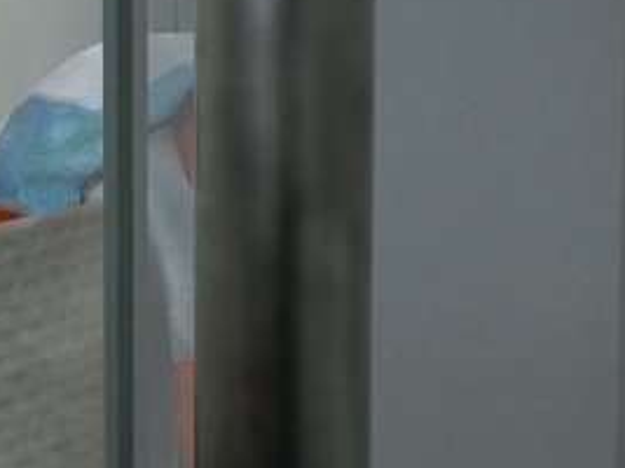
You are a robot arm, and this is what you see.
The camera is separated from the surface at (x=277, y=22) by 11.4 cm.
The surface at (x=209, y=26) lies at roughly 11.8 cm from the camera.
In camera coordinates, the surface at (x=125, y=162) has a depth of 21.4 cm.
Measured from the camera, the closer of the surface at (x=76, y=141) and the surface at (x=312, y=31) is the surface at (x=312, y=31).
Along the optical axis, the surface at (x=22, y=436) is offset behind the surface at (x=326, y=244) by 36.9 cm.
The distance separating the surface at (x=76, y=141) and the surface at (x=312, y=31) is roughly 43.1 cm.
